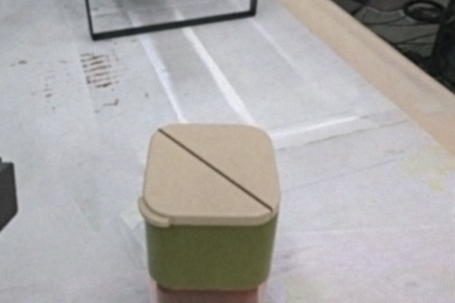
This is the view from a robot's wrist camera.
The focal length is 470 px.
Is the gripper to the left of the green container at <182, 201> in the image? Nope.
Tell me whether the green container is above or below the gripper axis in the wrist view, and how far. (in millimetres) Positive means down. 41
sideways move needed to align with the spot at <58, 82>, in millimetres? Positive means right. -158
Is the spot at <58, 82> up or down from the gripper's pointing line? down
